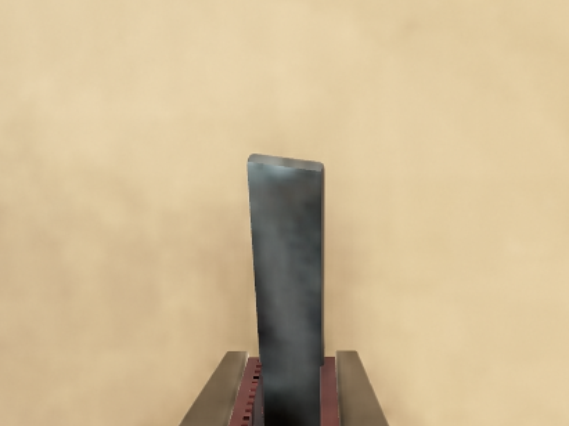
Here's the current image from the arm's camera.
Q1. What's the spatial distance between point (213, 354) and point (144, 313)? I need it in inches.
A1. 0.8 in.

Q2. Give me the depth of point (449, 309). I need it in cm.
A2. 22.8 cm.

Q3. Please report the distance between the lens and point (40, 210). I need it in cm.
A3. 21.9 cm.

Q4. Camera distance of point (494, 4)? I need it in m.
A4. 0.194 m.

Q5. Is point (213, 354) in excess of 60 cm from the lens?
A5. No.

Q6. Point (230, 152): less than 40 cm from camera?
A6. Yes.

